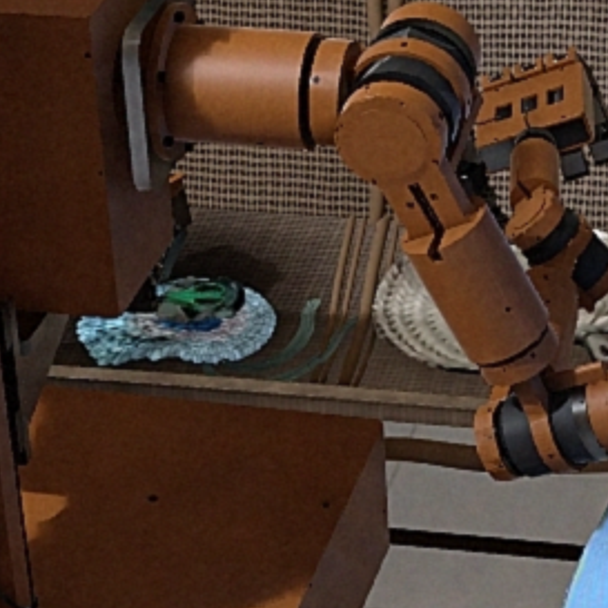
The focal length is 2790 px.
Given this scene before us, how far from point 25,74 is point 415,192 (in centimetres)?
35.0

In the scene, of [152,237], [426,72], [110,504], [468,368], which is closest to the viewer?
[426,72]

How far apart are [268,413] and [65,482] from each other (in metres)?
0.24

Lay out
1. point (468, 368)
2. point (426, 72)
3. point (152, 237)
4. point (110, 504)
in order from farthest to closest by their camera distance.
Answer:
point (468, 368) > point (110, 504) > point (152, 237) > point (426, 72)

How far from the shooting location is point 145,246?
2.55 meters

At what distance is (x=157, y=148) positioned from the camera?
2425 mm

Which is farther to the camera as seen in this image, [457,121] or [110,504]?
[110,504]

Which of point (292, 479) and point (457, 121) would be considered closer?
point (457, 121)

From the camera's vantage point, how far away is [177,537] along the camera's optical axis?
9.016 ft

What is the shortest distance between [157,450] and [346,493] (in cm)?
21.7

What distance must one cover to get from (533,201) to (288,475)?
0.38 metres

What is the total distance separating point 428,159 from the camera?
2.35 metres

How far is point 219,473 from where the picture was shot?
9.336 feet

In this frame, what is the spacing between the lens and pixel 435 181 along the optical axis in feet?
7.74

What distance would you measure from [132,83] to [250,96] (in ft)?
0.33

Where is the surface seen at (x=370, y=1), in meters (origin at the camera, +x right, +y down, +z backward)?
(0.078, -0.354, -3.273)

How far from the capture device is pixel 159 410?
2958mm

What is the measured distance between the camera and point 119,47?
2430mm

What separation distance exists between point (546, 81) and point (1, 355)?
30.43 inches

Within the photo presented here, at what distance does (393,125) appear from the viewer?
7.653 feet

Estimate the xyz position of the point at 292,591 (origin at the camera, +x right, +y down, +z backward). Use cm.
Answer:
(-1.1, 27.4, -265.9)

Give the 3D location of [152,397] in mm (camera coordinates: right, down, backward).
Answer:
(-162, 100, -2982)
